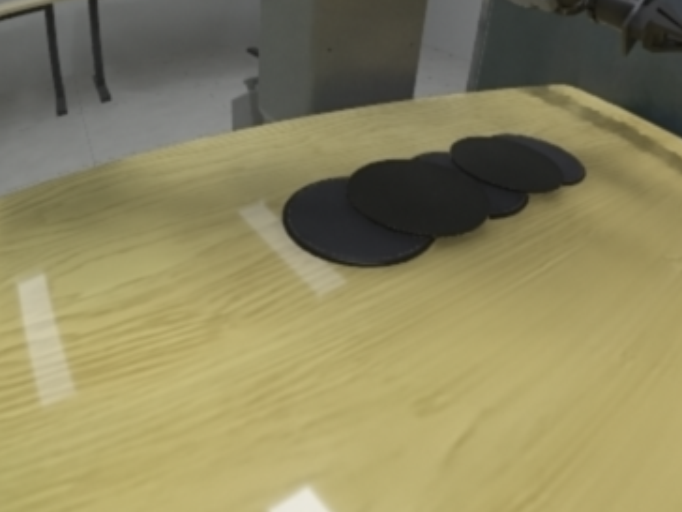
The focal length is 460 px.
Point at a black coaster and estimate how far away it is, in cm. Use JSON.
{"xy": [489, 156], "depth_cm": 43.0}
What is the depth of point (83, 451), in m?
0.162
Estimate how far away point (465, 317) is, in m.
0.264
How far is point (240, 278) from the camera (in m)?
0.268
